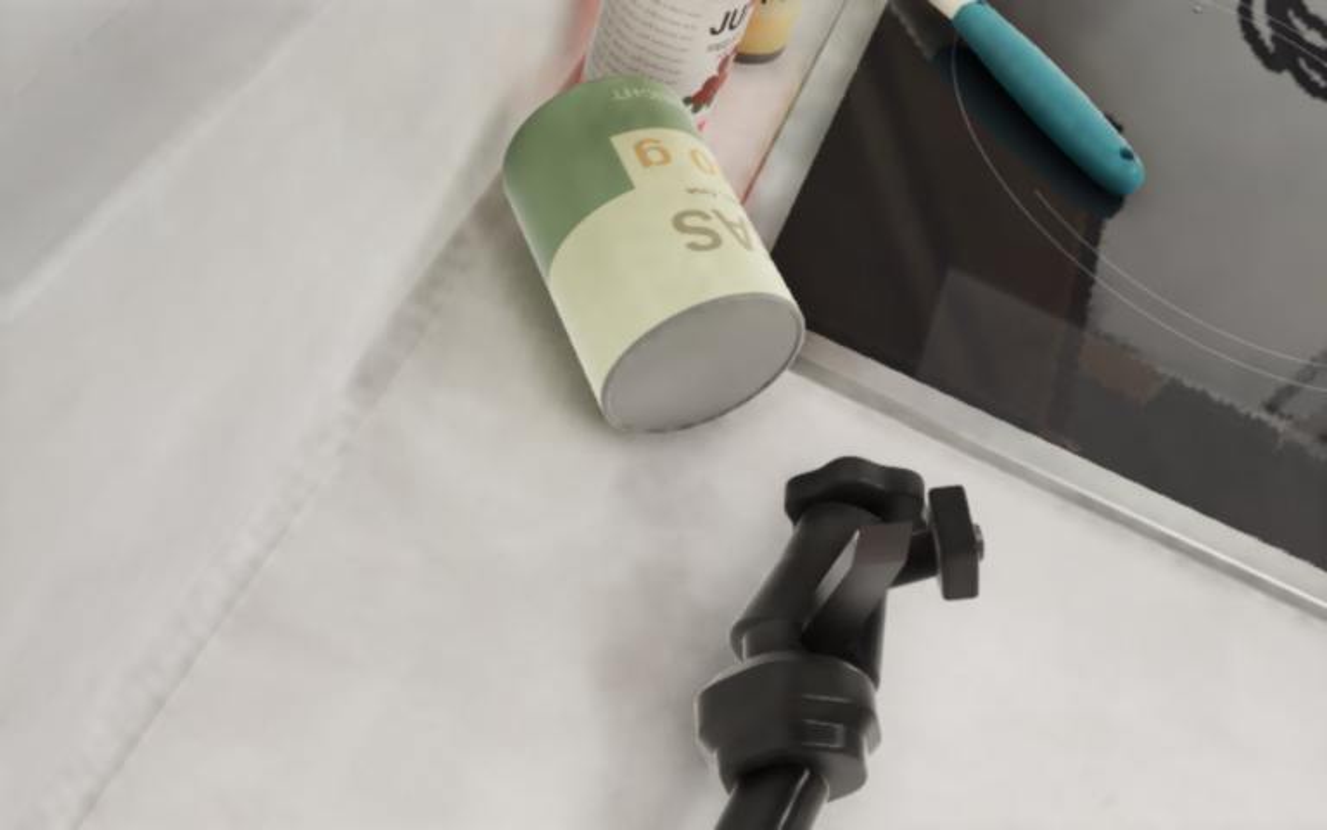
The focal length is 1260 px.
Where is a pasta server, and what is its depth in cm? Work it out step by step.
Location: (1111, 163)
Opposite edges: (1021, 105), (1057, 69)
Size in pixels = √((1057 - 1021)² + (105 - 69)²) = 51 px
Actual size ≈ 1.4 cm
Depth = focal length × actual size / size in pixels = 1260 × 1.4 / 51 = 34.6 cm
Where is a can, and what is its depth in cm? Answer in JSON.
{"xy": [641, 338], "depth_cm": 22.3}
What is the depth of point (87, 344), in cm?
13.3
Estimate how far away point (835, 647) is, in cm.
19.5
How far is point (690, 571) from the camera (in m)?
0.237
